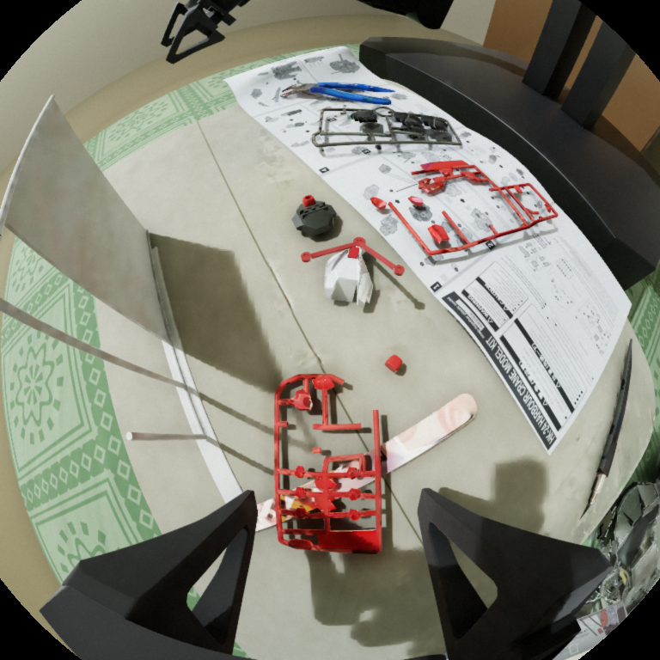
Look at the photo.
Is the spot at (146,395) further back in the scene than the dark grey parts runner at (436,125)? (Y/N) N.
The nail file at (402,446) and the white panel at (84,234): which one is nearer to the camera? white panel
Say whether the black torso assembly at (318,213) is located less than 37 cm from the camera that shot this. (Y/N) Y.
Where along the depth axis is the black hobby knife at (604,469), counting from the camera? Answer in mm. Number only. 108
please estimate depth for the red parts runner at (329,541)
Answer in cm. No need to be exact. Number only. 11
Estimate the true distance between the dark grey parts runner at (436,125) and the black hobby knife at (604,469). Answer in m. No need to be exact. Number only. 0.30
